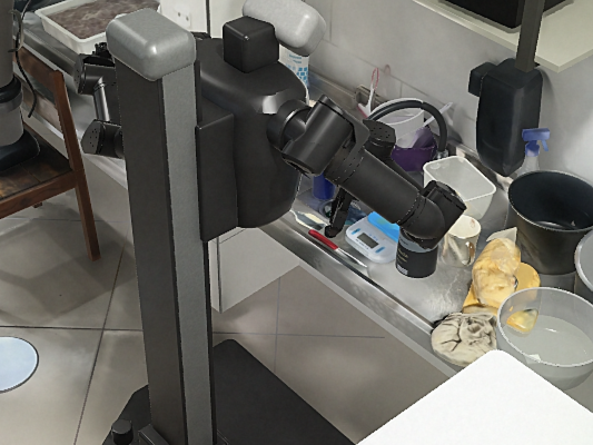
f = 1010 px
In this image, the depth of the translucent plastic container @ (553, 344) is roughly 2.13 m.
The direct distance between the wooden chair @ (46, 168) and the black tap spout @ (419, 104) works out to 1.43 m.
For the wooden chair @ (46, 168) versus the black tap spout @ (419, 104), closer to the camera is the black tap spout.
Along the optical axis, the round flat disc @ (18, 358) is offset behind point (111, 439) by 0.61 m.
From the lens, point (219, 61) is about 2.01 m away.
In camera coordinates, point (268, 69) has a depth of 1.99 m.
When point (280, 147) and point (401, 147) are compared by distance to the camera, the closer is point (280, 147).
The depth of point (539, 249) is 2.30 m.
